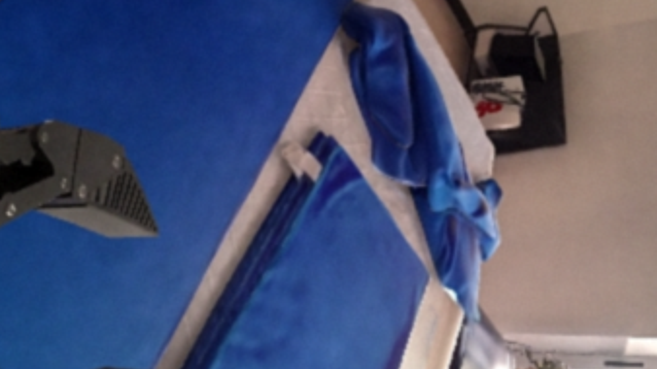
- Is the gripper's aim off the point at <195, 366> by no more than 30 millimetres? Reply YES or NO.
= NO
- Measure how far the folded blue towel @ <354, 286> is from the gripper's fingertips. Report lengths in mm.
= 351
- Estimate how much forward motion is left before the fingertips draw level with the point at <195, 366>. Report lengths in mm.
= 178
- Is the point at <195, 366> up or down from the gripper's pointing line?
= down
